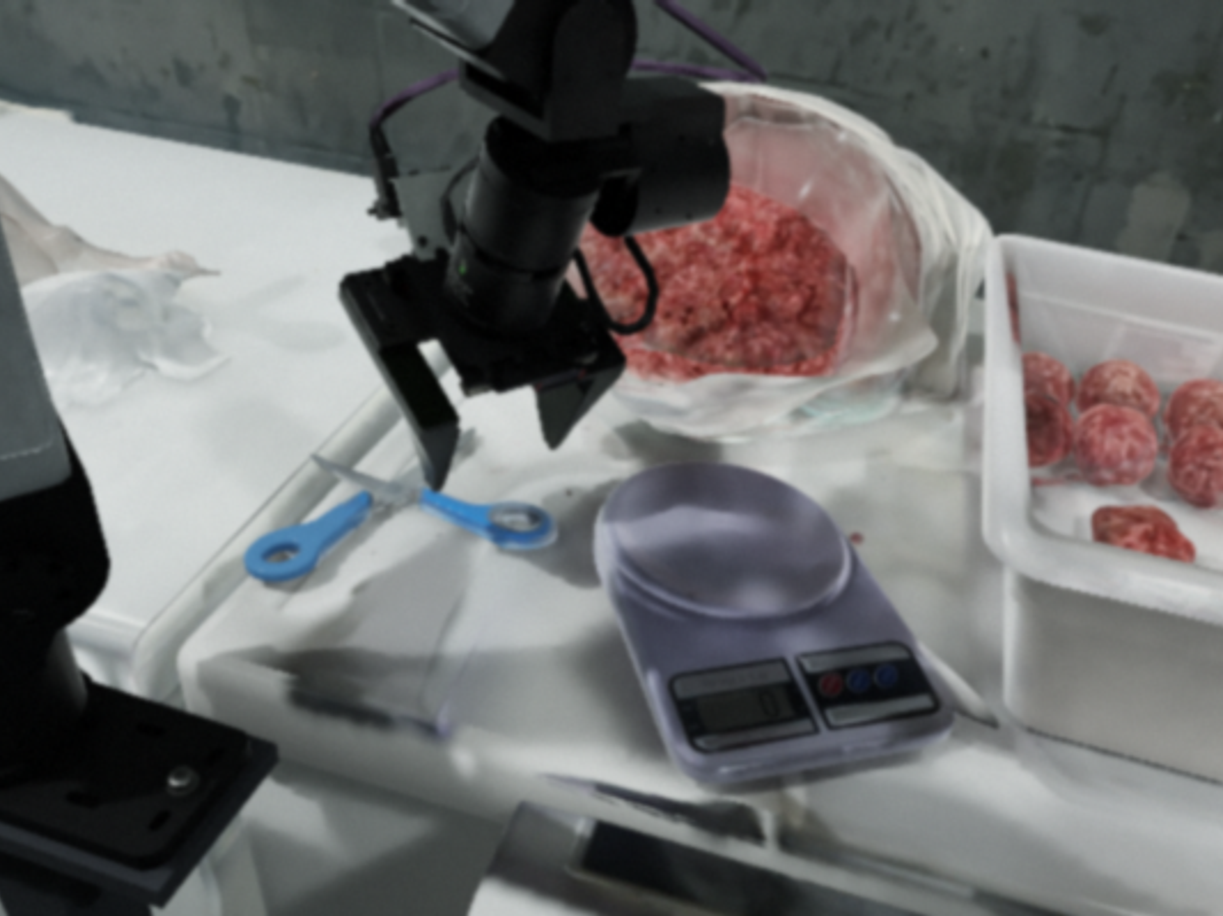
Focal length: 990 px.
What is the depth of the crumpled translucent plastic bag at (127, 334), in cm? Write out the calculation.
Real size ≈ 8.5 cm
Opposite edges: (109, 271), (140, 380)
Size in pixels = √((140 - 109)² + (380 - 271)²) = 113 px
Distance = focal length · real size / size in pixels = 990 · 8.5 / 113 = 74.5 cm
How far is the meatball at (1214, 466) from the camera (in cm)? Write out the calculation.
Real size ≈ 5.9 cm
Opposite edges: (1214, 427), (1214, 509)
Size in pixels = 509 - 427 = 82 px
Distance = focal length · real size / size in pixels = 990 · 5.9 / 82 = 71.2 cm
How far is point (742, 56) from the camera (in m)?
0.437
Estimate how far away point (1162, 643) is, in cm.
46.1
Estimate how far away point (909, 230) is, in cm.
82.6
